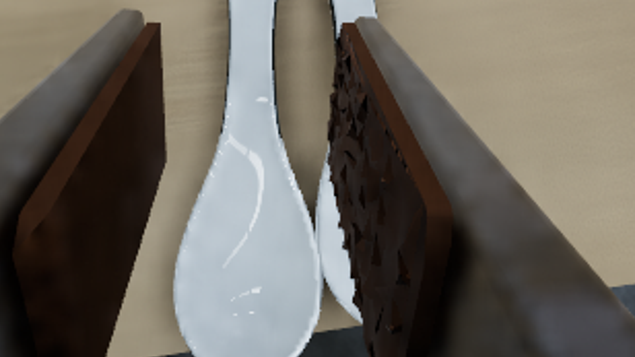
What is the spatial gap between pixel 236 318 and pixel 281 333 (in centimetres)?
1.5

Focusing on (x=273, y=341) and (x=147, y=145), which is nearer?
(x=147, y=145)

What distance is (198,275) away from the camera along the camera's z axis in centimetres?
17.1

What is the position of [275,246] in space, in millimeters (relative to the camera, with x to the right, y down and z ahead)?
(-14, 20, 175)

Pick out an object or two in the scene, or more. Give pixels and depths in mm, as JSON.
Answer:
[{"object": "white soup spoon", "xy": [262, 320], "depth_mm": 176}]

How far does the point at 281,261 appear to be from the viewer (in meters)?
0.18

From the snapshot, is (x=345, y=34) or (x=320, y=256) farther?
(x=320, y=256)

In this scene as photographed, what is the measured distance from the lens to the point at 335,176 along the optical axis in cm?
8.5

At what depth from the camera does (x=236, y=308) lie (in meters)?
0.18

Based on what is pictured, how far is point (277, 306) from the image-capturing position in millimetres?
176

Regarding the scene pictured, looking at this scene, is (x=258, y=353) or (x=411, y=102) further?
(x=258, y=353)

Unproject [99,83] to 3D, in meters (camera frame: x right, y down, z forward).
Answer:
(-0.024, -0.011, 0.058)

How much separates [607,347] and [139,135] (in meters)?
0.05

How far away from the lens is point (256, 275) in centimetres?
17.9

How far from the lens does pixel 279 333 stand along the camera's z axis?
6.75 inches

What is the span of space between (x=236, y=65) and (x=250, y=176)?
35mm

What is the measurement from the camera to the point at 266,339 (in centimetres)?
17.1

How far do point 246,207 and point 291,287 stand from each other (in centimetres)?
2.8
